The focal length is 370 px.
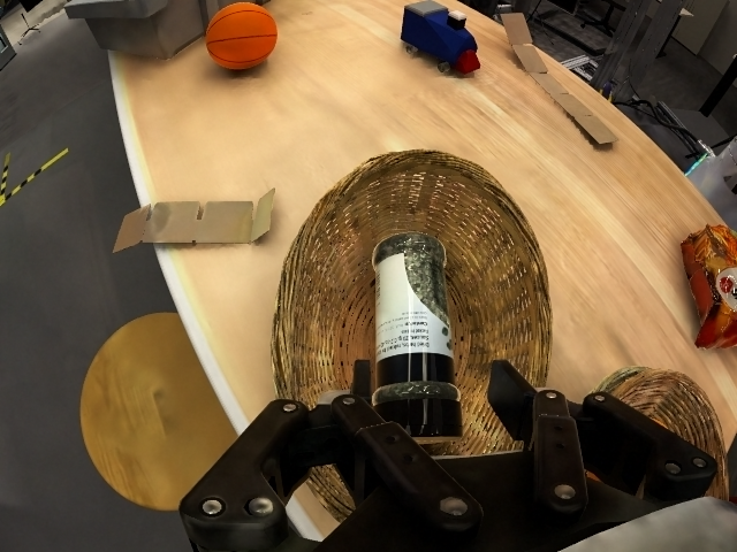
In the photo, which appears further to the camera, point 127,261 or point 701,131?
point 127,261

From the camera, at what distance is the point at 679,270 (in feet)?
0.950

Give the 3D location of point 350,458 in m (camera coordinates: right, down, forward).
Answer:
(-0.006, 0.060, 0.111)

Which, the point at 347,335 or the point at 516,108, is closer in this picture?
the point at 347,335

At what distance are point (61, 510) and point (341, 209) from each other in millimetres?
1665

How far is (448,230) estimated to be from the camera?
0.258m

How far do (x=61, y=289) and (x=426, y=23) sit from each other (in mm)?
1813

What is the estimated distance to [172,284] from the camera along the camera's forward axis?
10.27 inches

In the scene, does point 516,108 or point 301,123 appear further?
point 516,108

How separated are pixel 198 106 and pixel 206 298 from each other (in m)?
0.245

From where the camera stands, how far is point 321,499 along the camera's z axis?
14.2cm

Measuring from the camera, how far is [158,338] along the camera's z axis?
21.25 inches

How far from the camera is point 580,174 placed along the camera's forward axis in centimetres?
33.6

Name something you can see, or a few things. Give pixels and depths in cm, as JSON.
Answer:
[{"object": "brown paper", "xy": [605, 136], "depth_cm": 35.8}, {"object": "orange basketball", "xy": [253, 29], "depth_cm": 33.0}, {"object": "bottle", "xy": [409, 273], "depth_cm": 21.4}, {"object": "brown strip", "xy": [230, 228], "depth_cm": 28.2}]

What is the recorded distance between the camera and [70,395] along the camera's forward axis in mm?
1098

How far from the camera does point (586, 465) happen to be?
4.09 inches

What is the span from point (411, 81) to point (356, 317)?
298mm

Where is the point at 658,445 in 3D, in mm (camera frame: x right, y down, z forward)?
(84, 49, 75)
